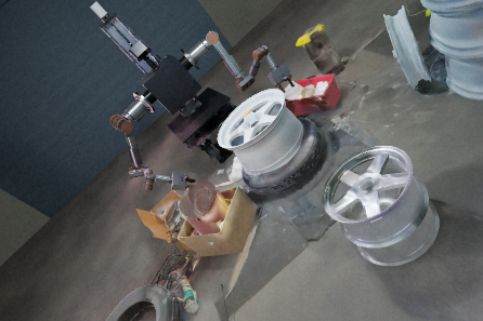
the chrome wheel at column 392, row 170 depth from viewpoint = 1.54 m
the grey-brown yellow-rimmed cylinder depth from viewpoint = 2.53 m
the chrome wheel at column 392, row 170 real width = 0.35 m
